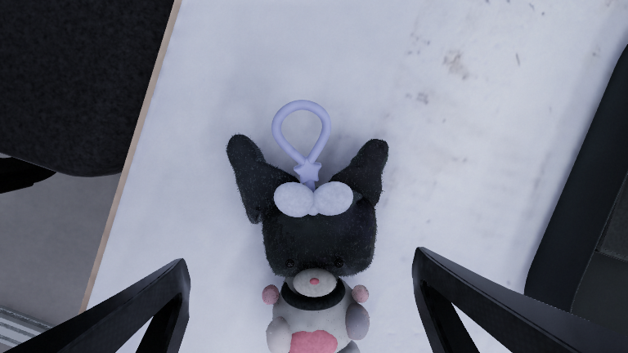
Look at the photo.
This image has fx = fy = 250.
the depth at the plush toy @ (307, 319), in centimeters? Number only.
=> 12.8
Tell me: the point at (38, 146) or the point at (321, 307), which is nearer the camera?
=> point at (321, 307)
What's the distance from my viewpoint to the point at (139, 53), in centimeters? Number only.
=> 33.8
which one closer to camera, the point at (508, 296) or the point at (346, 303)?
=> point at (508, 296)
Determine whether the point at (609, 241) is positioned at a distance of less than 40 centimeters from the camera. (yes/no)
=> yes
Find the distance between the plush toy @ (307, 319) and the point at (118, 46). Give it in centimeters. Number only.
=> 41.4
Taking 20 centimeters as the threshold, is the point at (118, 46) beyond it from the camera? (yes/no)
=> yes
